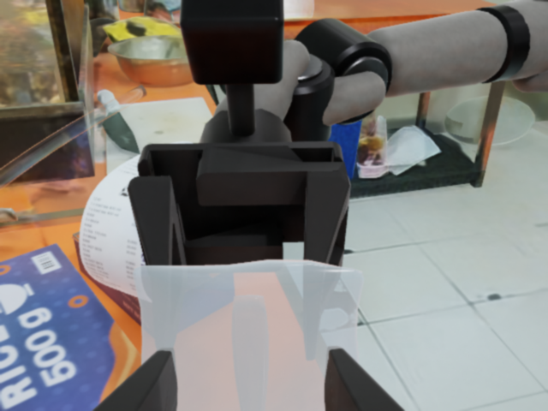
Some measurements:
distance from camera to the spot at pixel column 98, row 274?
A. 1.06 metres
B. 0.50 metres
B
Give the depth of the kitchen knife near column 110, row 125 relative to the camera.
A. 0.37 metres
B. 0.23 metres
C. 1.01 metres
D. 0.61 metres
C
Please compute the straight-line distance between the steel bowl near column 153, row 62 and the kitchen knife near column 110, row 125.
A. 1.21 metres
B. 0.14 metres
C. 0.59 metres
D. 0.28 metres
D
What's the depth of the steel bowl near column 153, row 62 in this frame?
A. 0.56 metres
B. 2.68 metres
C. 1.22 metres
C
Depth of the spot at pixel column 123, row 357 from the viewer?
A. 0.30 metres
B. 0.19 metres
A
